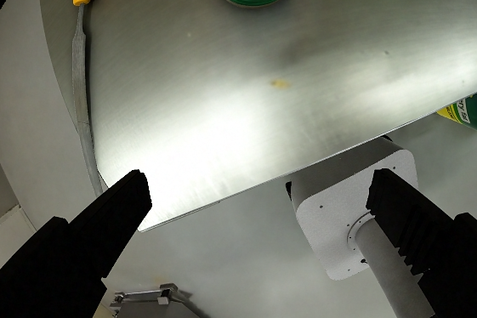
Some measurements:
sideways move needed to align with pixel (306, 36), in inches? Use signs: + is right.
1.4
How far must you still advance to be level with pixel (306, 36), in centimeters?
10.2
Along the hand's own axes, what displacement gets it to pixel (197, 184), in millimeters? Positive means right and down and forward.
(-55, 50, 101)
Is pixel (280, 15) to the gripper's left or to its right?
right
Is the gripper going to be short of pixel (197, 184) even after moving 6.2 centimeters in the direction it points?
Yes.
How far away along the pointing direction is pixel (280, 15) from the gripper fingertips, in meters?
0.103
